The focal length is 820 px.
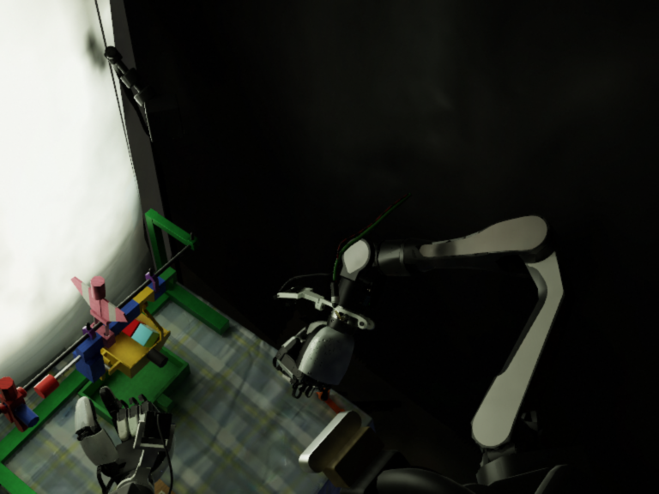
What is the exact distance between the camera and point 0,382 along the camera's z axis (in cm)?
111.2

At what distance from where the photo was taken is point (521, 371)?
1049 millimetres

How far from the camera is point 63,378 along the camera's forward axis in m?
1.47

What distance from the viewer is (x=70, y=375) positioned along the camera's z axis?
4.798 feet

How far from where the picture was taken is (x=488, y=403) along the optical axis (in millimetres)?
1047

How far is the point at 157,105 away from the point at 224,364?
0.53m

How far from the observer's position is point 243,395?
4.820 feet

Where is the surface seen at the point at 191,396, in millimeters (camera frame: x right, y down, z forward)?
(-245, 266, 1463)

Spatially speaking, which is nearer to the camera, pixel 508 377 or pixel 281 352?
pixel 508 377

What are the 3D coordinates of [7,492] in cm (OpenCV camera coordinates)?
(-52.8, 40.3, 135.0)

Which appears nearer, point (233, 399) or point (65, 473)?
point (65, 473)

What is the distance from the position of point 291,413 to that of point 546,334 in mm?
555

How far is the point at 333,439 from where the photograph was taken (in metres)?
0.94

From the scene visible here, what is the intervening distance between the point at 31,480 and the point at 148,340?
306mm

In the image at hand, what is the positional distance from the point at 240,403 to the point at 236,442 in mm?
72

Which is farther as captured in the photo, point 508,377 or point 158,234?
point 158,234

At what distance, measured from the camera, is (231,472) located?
4.553 ft
